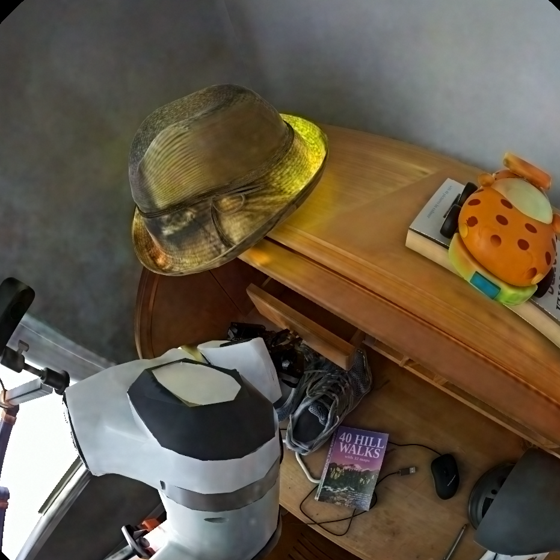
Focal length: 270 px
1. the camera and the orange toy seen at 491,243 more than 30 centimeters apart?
Nope.
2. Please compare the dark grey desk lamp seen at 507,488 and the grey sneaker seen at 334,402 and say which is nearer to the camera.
The dark grey desk lamp.
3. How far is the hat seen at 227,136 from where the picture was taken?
Approximately 22 centimeters.
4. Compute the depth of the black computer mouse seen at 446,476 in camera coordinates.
Approximately 36 centimeters.
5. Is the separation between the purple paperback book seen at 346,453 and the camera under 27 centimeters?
Nope.
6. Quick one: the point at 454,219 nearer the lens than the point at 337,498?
Yep.
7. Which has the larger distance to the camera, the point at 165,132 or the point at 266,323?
The point at 266,323.
